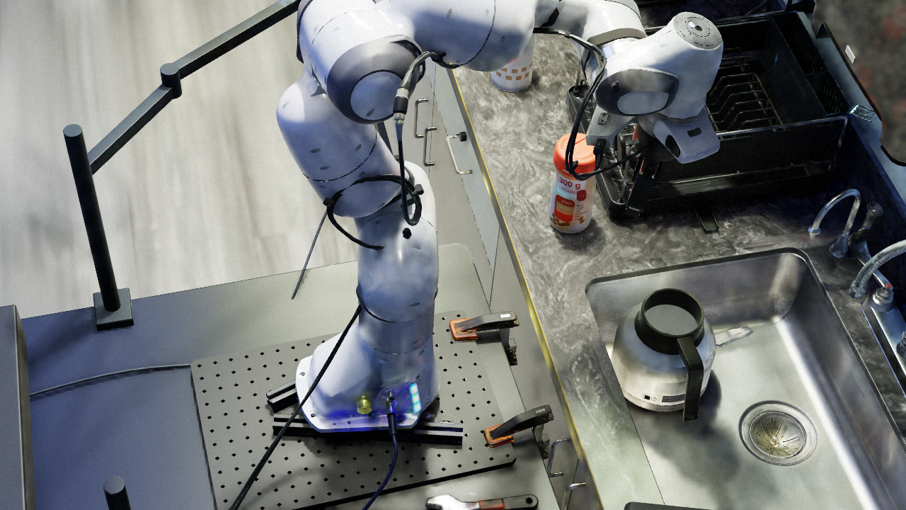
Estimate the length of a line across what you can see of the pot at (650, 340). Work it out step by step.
Physical size ≈ 20.2 cm
Edges: (647, 409), (680, 289)
Size in the image = √((680 − 647)² + (409 − 289)²) = 124 px
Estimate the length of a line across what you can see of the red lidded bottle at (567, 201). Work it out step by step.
Physical size ≈ 7.2 cm
Edges: (550, 198), (593, 206)
Size in the image = √((593 − 550)² + (206 − 198)²) = 44 px
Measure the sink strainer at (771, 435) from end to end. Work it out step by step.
Physical size ≈ 8.7 cm
Edges: (750, 435), (803, 435)
Size in the image = 803 − 750 = 53 px
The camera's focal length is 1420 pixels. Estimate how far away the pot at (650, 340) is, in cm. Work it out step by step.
Distance from the camera = focal length × physical size / size in the image = 1420 × 20.2 / 124 = 231.3 cm
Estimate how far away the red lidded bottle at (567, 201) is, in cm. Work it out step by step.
Distance from the camera = focal length × physical size / size in the image = 1420 × 7.2 / 44 = 232.4 cm
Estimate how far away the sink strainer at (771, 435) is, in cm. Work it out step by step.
Distance from the camera = focal length × physical size / size in the image = 1420 × 8.7 / 53 = 233.1 cm
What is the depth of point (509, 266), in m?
2.46
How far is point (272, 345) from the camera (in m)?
2.30
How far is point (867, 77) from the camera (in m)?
1.93
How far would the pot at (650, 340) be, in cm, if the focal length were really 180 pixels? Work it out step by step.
Distance from the camera = focal length × physical size / size in the image = 180 × 20.2 / 124 = 29.3 cm
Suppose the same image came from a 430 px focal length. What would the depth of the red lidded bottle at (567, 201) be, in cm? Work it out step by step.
Distance from the camera = focal length × physical size / size in the image = 430 × 7.2 / 44 = 70.4 cm
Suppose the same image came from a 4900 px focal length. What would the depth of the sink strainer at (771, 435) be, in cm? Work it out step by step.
Distance from the camera = focal length × physical size / size in the image = 4900 × 8.7 / 53 = 804.3 cm
